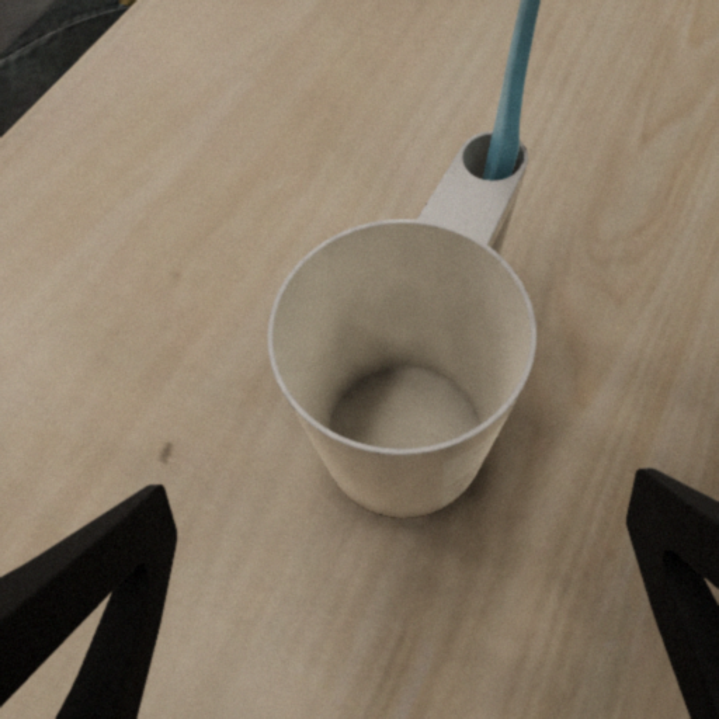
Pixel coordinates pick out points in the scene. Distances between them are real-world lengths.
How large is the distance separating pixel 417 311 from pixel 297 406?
0.082 meters

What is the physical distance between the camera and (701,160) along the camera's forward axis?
305 millimetres

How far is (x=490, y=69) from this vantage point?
1.136 ft

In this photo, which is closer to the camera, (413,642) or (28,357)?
(413,642)

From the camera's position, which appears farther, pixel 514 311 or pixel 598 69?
pixel 598 69

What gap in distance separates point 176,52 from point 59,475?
271 mm

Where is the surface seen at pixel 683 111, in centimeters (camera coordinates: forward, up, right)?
(32.1, 13.4, 17.5)

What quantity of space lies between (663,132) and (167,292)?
0.272 m

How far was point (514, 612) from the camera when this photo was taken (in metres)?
0.219

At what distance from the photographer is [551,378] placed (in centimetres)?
25.8

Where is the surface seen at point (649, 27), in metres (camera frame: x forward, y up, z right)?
(0.352, 0.197, 0.172)

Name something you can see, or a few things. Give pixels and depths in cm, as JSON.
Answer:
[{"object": "white cup", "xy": [454, 343], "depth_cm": 22.9}, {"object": "blue toothbrush", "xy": [504, 128], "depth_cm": 17.5}]

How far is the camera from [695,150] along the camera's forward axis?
0.308 meters

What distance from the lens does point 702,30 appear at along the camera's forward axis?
34.8 cm

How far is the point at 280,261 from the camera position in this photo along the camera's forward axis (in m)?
0.296

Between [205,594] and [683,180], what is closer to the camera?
[205,594]

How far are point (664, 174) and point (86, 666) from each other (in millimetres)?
322

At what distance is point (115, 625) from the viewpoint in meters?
0.100
